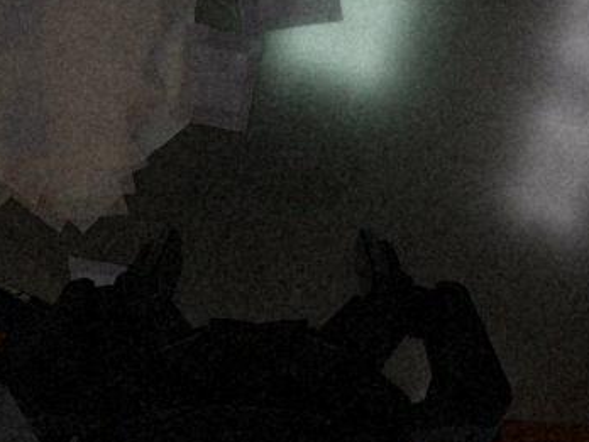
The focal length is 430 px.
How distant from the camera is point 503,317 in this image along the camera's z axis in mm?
360

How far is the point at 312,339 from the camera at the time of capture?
11.2cm

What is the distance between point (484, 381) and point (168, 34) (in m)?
0.26

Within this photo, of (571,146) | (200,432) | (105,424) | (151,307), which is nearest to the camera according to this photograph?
(200,432)

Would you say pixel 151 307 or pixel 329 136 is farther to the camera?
pixel 329 136

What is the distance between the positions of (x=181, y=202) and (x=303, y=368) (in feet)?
0.77

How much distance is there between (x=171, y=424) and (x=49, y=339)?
0.237 ft

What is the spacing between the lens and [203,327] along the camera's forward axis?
127 millimetres

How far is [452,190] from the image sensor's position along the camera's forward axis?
31.1 centimetres

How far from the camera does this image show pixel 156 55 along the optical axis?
0.26m

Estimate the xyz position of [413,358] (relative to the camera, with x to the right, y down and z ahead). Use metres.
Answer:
(0.110, 0.127, 0.377)

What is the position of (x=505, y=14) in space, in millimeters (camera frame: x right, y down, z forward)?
(150, -144, 257)

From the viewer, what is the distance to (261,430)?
0.215 ft

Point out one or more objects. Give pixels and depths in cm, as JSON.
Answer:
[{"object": "small packet", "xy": [266, 4], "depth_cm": 25.3}]

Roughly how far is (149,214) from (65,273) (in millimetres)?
107

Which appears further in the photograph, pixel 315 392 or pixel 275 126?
pixel 275 126

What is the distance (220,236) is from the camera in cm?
32.5

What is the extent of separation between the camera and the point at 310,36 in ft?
0.88
